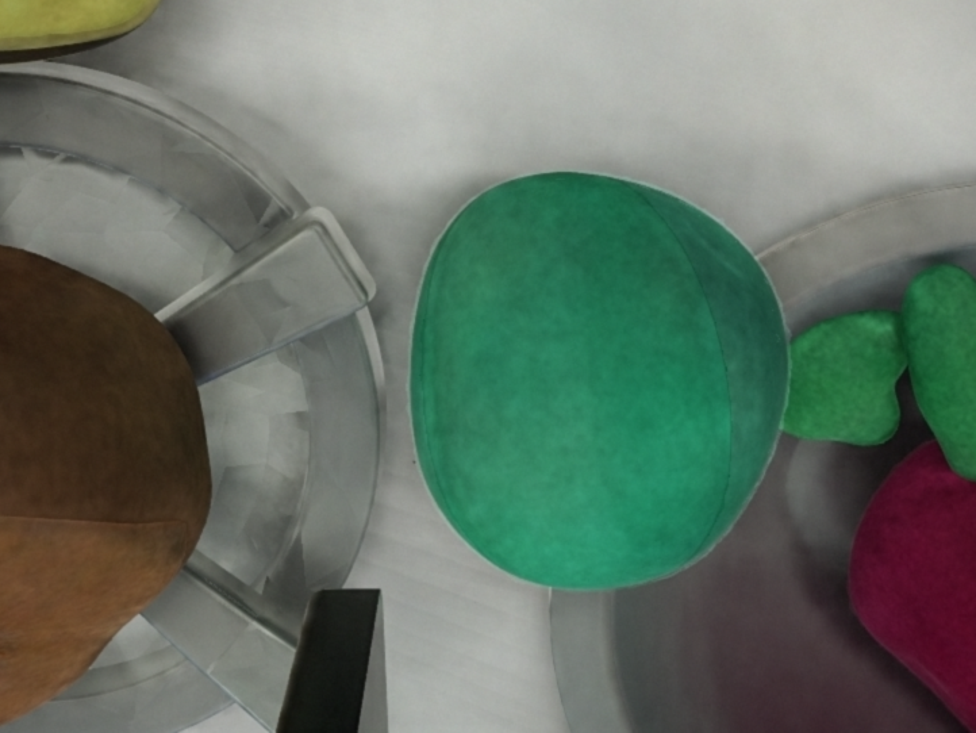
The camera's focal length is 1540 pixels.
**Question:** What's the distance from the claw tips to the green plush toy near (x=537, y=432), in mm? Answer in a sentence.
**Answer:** From the fingertips, the distance to the green plush toy near (x=537, y=432) comes to 70 millimeters.

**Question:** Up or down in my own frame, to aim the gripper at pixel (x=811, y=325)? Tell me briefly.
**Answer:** It's down in the gripper's frame.

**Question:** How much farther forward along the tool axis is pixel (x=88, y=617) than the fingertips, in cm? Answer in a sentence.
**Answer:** Pixel (x=88, y=617) lies ahead of the gripper tips, along the gripper axis, by 6 centimeters.

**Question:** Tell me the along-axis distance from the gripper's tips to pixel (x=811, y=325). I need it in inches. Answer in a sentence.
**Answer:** Along the gripper's pointing direction, pixel (x=811, y=325) lies ahead of the fingertips by 7 inches.

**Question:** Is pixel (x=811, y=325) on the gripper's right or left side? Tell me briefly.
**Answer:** Measured against the claw, pixel (x=811, y=325) lies right.

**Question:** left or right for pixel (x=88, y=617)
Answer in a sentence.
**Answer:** With respect to the fingers, pixel (x=88, y=617) is located on the left.

